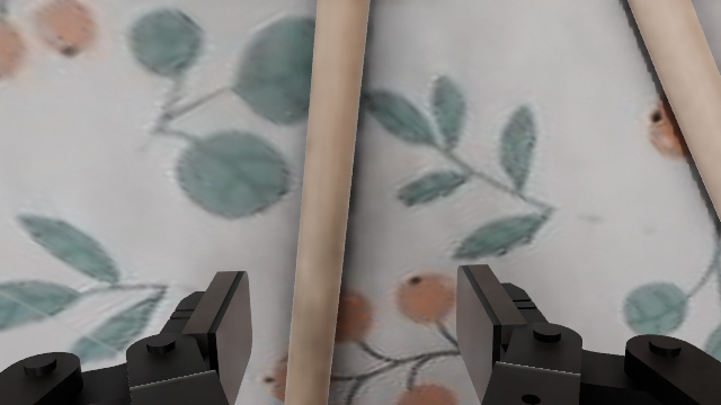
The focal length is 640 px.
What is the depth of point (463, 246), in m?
0.219
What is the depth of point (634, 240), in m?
0.219
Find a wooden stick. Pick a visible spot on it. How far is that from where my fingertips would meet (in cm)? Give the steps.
Where the fingertips would meet: at (354, 310), depth ≈ 15.5 cm
Wooden stick: at (346, 57), depth ≈ 18.7 cm
Forward = object depth - fingertip depth = 18.7 - 15.5 = 3.2 cm
Right of the fingertips ≈ -0.3 cm
Down from the fingertips ≈ -6.9 cm
Total distance = √(forward² + right² + down²) = √(3.2² + (-0.3)² + (-6.9)²) = 7.6 cm
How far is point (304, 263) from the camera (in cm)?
20.5
